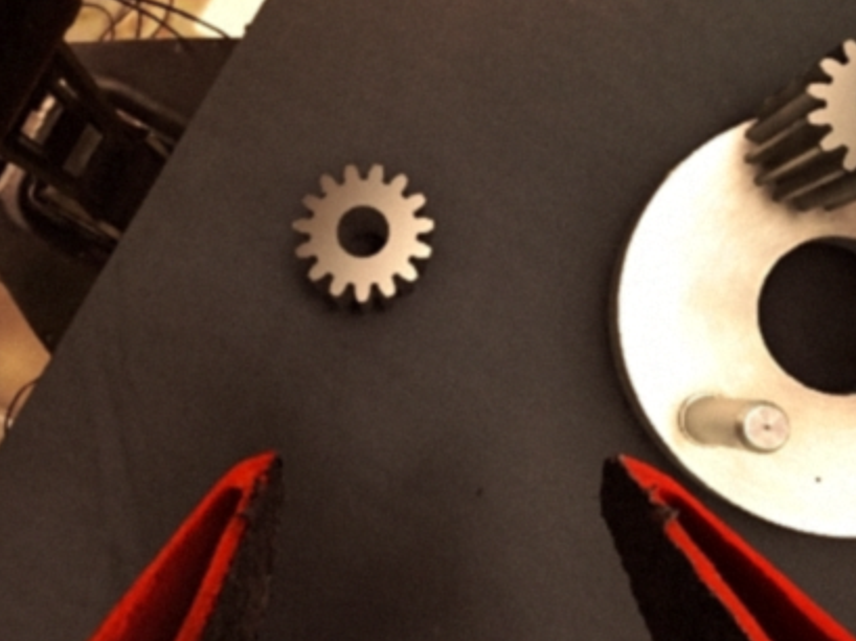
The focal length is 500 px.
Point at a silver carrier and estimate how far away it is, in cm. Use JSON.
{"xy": [710, 197], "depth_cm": 16.1}
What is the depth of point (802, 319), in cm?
16.5
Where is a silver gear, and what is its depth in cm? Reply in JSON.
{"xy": [800, 137], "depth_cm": 14.3}
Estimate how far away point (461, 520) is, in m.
0.166
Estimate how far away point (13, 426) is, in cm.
17.5
